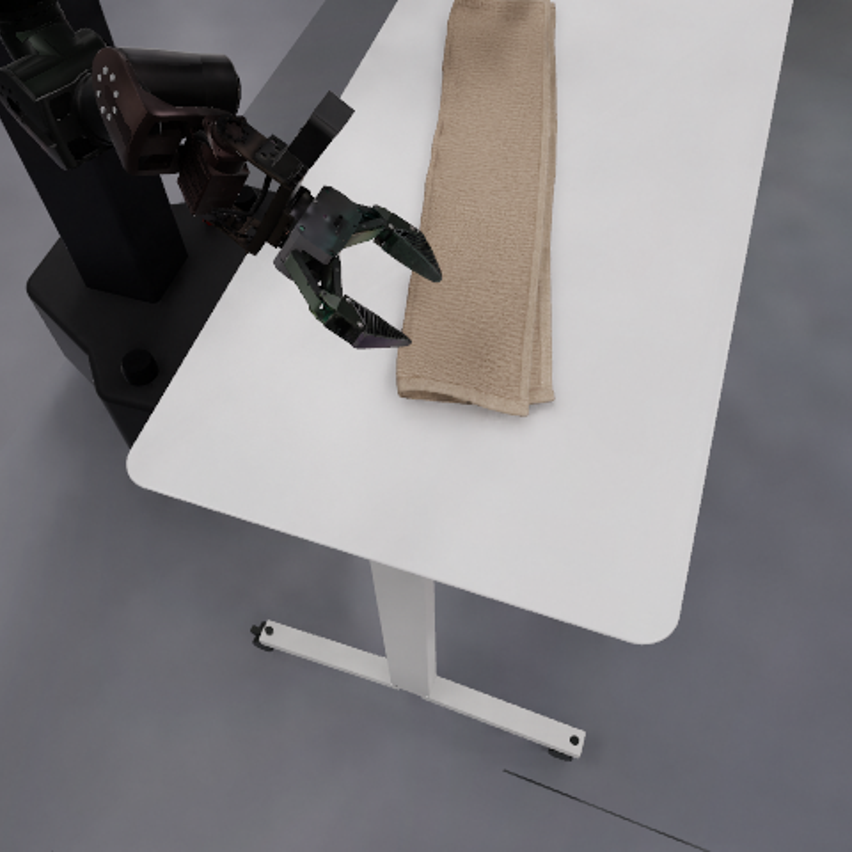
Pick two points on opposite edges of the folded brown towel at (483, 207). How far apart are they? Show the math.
Actual span: about 16.7 cm
Endpoints: (422, 207), (551, 208)
Span in pixels = sqrt((551 - 422)^2 + (208 - 207)^2) = 129 px
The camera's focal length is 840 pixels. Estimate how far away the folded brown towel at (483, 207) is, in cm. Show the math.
Distance from the camera = focal length * actual span / span in pixels = 840 * 16.7 / 129 = 108.7 cm
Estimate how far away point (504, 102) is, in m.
1.21
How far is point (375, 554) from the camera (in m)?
0.85
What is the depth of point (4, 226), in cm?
236.1
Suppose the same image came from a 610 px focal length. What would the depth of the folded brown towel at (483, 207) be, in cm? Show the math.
Distance from the camera = focal length * actual span / span in pixels = 610 * 16.7 / 129 = 79.0 cm
